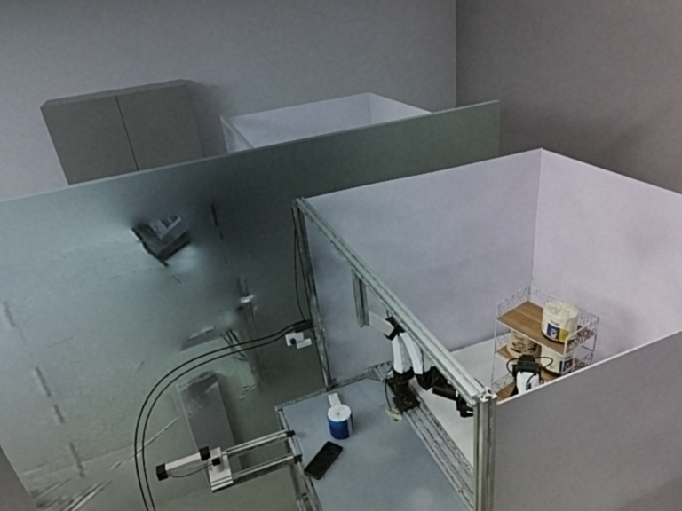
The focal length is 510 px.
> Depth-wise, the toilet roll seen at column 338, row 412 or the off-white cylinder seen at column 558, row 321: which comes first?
the off-white cylinder
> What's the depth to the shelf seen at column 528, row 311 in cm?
203cm
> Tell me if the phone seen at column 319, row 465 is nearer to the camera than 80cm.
no
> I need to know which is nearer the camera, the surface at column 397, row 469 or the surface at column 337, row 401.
the surface at column 397, row 469
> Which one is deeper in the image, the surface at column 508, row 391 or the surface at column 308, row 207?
the surface at column 508, row 391
